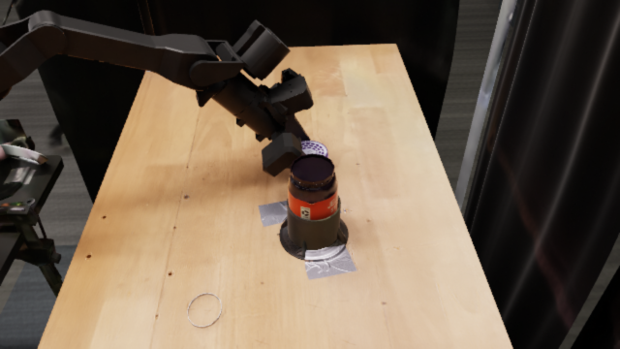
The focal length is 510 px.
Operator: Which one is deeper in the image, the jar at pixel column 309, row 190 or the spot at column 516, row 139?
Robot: The spot at column 516, row 139
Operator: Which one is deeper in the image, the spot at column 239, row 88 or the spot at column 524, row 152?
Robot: The spot at column 524, row 152
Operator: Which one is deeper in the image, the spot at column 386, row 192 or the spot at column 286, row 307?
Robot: The spot at column 386, row 192
